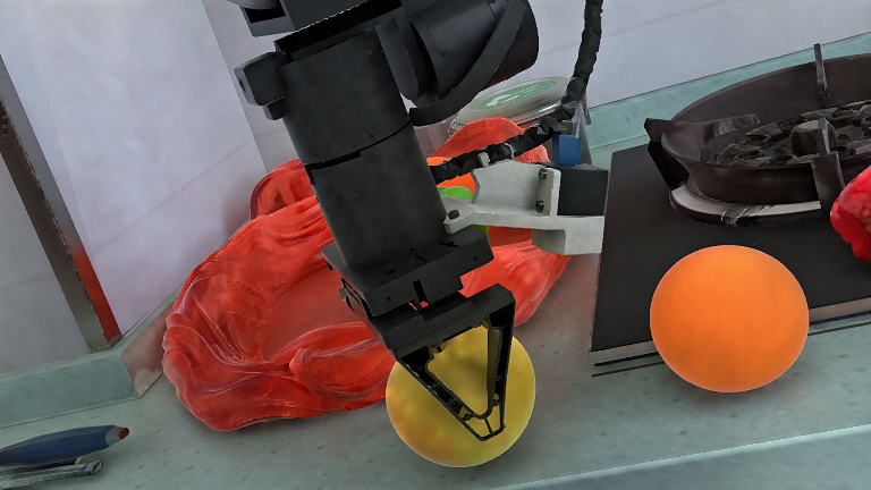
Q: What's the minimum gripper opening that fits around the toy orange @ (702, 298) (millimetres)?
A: approximately 77 mm
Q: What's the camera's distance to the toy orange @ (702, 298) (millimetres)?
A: approximately 487 mm
